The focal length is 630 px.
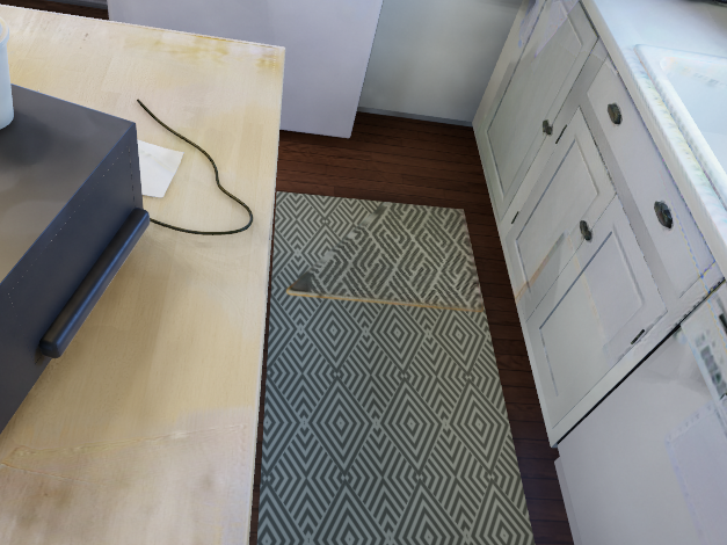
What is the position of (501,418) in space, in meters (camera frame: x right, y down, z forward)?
(0.396, 0.418, 1.842)

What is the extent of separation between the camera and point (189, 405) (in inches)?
29.82

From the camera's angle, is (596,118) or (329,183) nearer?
(596,118)

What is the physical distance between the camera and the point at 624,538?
4.570ft

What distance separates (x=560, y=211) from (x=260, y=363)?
4.113 ft

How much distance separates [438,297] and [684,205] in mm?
908

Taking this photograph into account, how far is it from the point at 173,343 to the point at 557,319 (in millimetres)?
1252

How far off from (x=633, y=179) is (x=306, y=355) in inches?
38.62

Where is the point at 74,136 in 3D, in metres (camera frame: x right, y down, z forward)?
(-0.334, -0.157, 0.714)

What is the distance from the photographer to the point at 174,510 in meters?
0.68

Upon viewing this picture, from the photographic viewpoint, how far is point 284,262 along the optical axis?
2036 mm

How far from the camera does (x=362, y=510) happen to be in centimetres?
159.1

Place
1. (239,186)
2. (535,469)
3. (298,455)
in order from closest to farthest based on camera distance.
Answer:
(239,186), (298,455), (535,469)

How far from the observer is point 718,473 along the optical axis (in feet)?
3.77

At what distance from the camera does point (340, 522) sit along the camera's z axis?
5.126ft

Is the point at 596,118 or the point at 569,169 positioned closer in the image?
the point at 596,118

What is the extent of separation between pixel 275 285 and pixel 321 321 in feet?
0.62

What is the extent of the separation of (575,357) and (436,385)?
40.7 centimetres

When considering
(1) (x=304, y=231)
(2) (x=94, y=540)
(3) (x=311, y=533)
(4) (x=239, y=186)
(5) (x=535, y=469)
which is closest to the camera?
(2) (x=94, y=540)

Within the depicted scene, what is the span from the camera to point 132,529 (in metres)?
0.66

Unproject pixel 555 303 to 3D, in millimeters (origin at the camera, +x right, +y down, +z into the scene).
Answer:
(535, 85, 1779)

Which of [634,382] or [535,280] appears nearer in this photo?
[634,382]

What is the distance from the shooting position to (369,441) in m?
1.71
